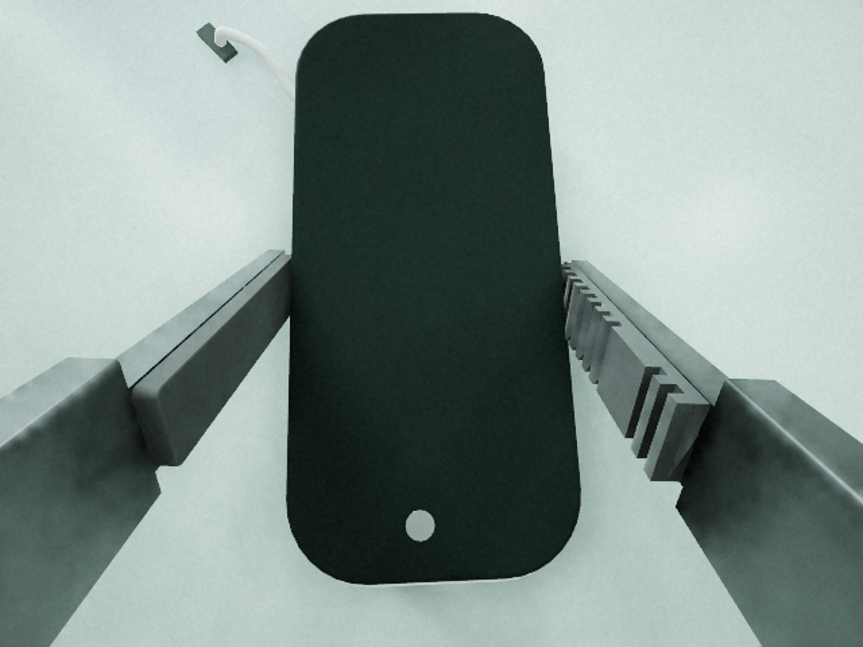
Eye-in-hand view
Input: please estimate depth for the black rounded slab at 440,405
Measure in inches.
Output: 3.4 in
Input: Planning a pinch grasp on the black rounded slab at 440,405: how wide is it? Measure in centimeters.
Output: 5.7 cm
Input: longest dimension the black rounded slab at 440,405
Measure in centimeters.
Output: 12.4 cm
